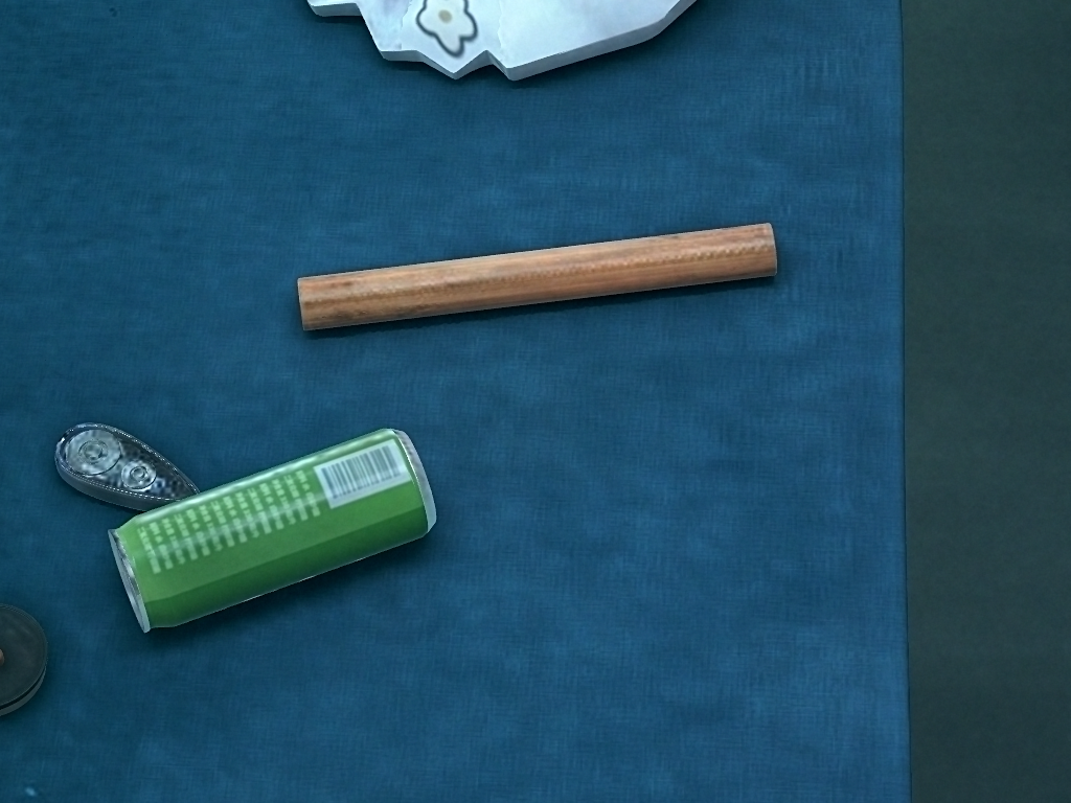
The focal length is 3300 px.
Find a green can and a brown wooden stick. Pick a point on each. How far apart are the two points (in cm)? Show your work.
Green can: at (291, 538), depth ≈ 152.8 cm
Brown wooden stick: at (594, 269), depth ≈ 164.3 cm
Gap in the image plane ≈ 19.3 cm
Depth gap = 164.3 - 152.8 = 11.5 cm
Distance = √(gap in the image plane² + depth gap²) = √(19.3² + 11.5²) = 22.5 cm
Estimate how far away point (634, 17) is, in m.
1.729
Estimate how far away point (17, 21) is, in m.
1.791
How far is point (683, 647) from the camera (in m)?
1.539
